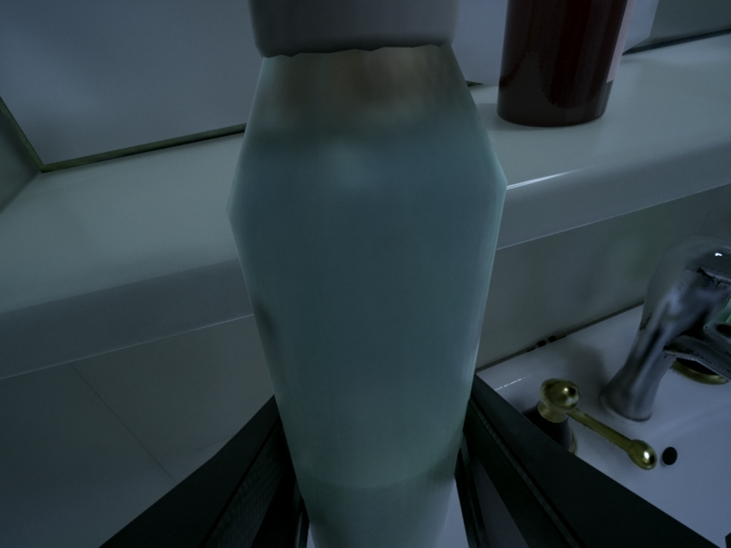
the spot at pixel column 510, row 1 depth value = 137 millimetres
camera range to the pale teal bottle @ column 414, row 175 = 41 millimetres
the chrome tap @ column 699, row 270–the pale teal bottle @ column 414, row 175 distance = 342 millimetres
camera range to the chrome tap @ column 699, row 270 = 279 millimetres
